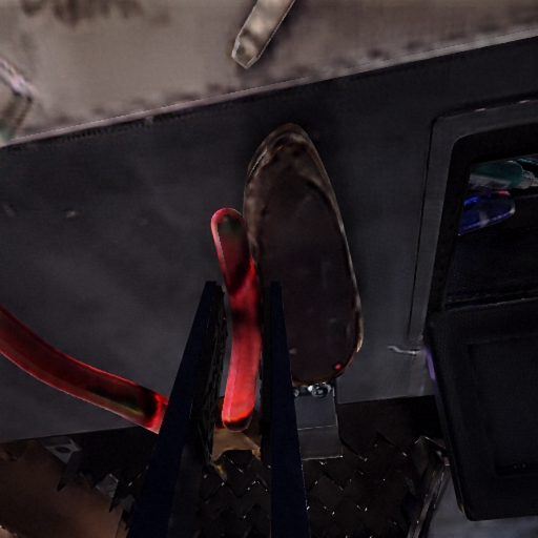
Prompt: how much distance between gripper fingers and the small elongated bar
Use cm.
Response: About 9.4 cm.

Prompt: How far in front of the end effector tip, along its axis, is the blue bottle, in cm?
Response: About 13.7 cm.

Prompt: Side of the blue bottle with respect to the end effector: left or right?
Response: Right.

